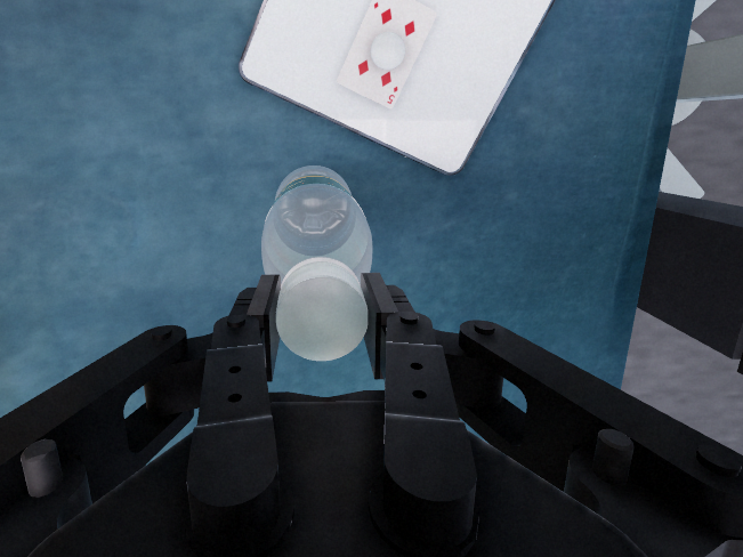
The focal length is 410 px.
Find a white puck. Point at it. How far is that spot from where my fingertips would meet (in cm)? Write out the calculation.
Where the fingertips would meet: at (321, 305), depth ≈ 15.1 cm
White puck: at (387, 57), depth ≈ 34.1 cm
Ahead = object depth − fingertip depth = 34.1 − 15.1 = 19.0 cm
Right of the fingertips ≈ 5.6 cm
Down from the fingertips ≈ -17.0 cm
Straight-line distance = √(ahead² + right² + down²) = √(19.0² + 5.6² + (-17.0)²) = 26.1 cm
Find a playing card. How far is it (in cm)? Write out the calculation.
Position in the image: (384, 7)
Edges: (357, 32), (415, 60)
Size in pixels = √((415 − 357)² + (60 − 32)²) = 64 px
Real size ≈ 5.5 cm
Depth = focal length × real size ÷ size in pixels = 410 × 5.5 ÷ 64 = 35.2 cm
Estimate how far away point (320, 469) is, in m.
0.065
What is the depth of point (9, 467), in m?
0.067
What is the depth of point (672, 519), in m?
0.063
